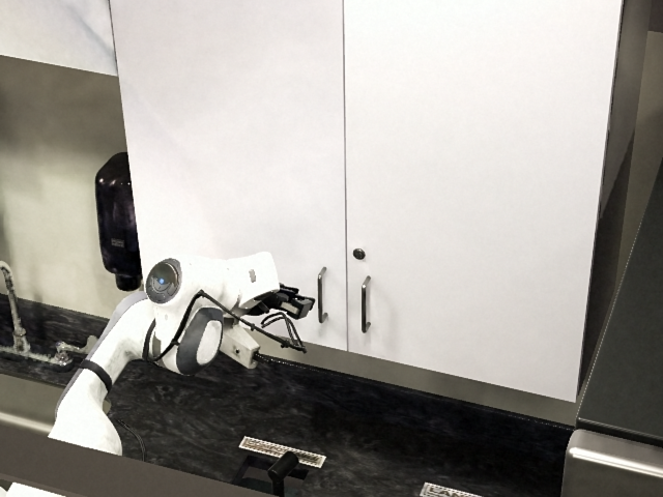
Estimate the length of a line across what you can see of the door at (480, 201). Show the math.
Real size ≈ 41.4 cm
Edge pixels: (347, 201), (600, 201)
Apparent size = 600 − 347 = 253 px
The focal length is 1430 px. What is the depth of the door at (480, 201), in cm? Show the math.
Depth = focal length × real size ÷ apparent size = 1430 × 41.4 ÷ 253 = 234.0 cm
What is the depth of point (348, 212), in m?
2.349
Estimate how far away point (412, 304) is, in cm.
241.4
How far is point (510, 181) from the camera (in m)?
2.203
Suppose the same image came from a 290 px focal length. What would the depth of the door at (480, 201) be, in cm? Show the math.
Depth = focal length × real size ÷ apparent size = 290 × 41.4 ÷ 253 = 47.5 cm
